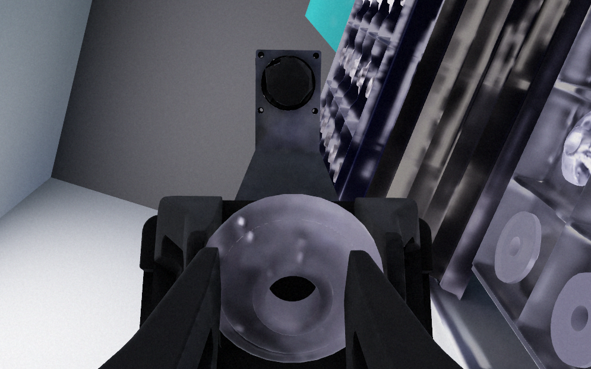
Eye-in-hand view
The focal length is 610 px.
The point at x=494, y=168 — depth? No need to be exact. 42 cm.
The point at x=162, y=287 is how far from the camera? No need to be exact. 19 cm.
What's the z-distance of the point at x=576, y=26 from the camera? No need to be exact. 38 cm.
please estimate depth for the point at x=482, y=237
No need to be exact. 43 cm.
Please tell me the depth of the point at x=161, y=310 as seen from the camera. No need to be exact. 9 cm.
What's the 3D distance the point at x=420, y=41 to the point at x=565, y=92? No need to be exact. 10 cm.
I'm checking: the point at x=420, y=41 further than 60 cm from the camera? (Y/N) N.
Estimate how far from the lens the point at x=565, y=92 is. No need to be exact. 32 cm.
